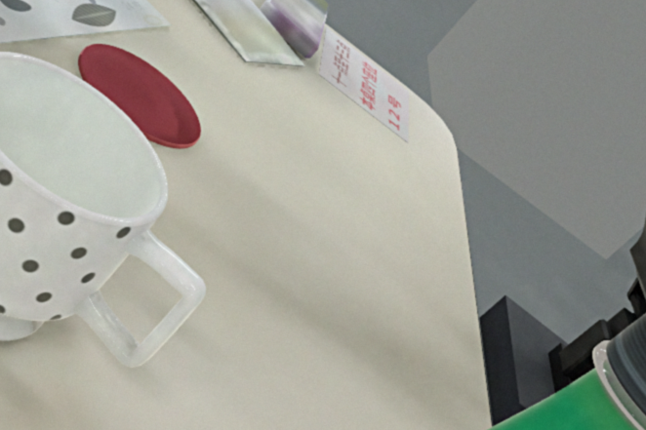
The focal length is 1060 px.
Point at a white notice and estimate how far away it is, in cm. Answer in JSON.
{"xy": [370, 97], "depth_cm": 93.3}
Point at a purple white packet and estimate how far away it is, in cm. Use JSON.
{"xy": [308, 11], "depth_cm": 94.6}
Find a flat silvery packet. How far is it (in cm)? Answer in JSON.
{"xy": [240, 19], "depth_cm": 84.1}
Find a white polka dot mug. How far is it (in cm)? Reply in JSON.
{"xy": [6, 219], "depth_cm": 36.7}
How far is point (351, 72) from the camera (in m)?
0.951
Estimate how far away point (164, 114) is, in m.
0.649
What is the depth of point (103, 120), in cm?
43.8
